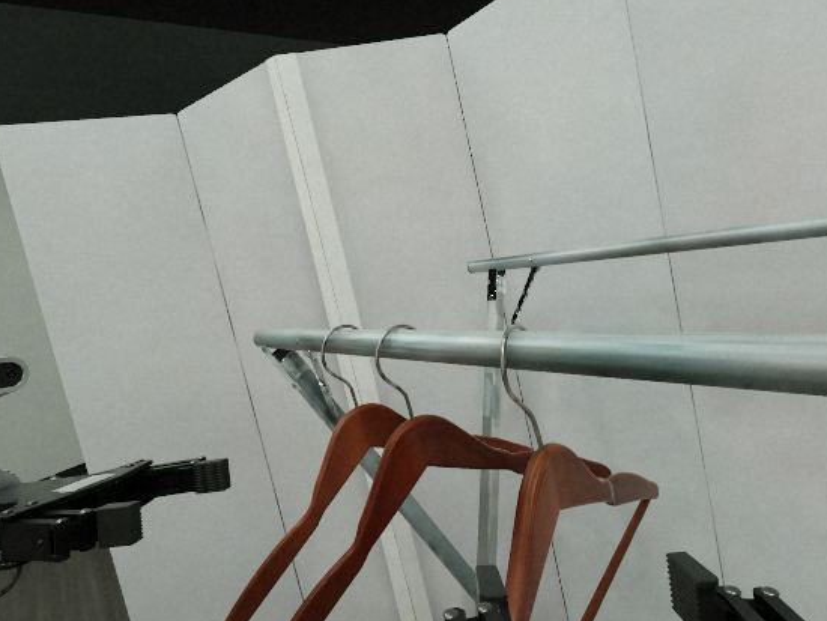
To center the metal clothes rack located at [802, 364] on the gripper's axis, what sideways and vertical motion is required, in centimeters? Leave out the unit. Count right and up as positive.
9.8, 7.4
For alignment with the point at [773, 348], how should the TCP move sideways and vertically in the tool frame, in centimeters? Leave out the unit. Count right and up as positive.
9.4, 8.1
How far left or right of the fingertips is the point at [739, 346], in centimeters? Leave out the unit. Positive means right.
8.5
Is the pointing axis of your fingers within 1 cm of the brown wooden hanger located at [557, 478]? Reply YES or NO.
NO.
Distance the end effector must still advance to come level with the brown wooden hanger located at [557, 478], in centimeters? Leave out the unit.
16.0
Which vertical way does the arm shift, in its camera's picture, to aim straight at the point at [739, 346]?
up
Moving forward 1 cm along where it's aimed, does the hand stay short of the point at [773, 348]? Reply YES or NO.
YES.
